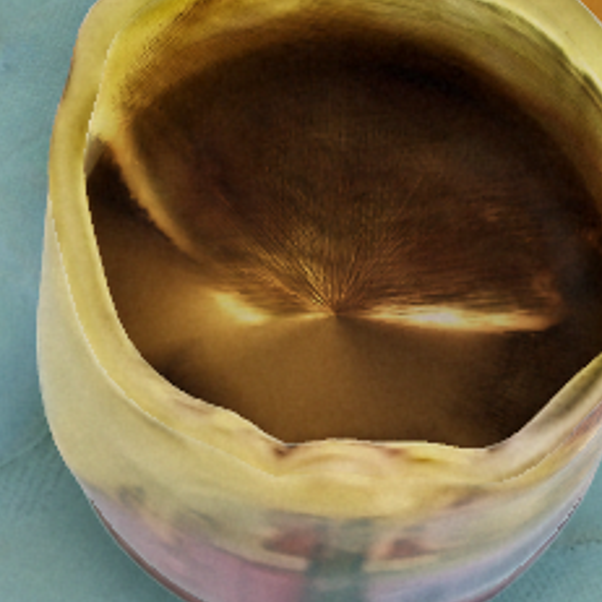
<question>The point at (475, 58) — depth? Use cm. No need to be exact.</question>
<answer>57</answer>
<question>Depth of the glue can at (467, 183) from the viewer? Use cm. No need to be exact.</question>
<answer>58</answer>
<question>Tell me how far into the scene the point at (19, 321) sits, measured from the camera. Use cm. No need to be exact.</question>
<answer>61</answer>
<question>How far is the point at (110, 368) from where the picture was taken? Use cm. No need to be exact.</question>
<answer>53</answer>
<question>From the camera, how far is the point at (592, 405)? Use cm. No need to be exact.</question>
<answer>53</answer>
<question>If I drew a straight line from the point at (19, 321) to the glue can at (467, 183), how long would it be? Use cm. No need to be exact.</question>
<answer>6</answer>
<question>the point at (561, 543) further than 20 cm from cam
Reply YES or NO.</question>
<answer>YES</answer>
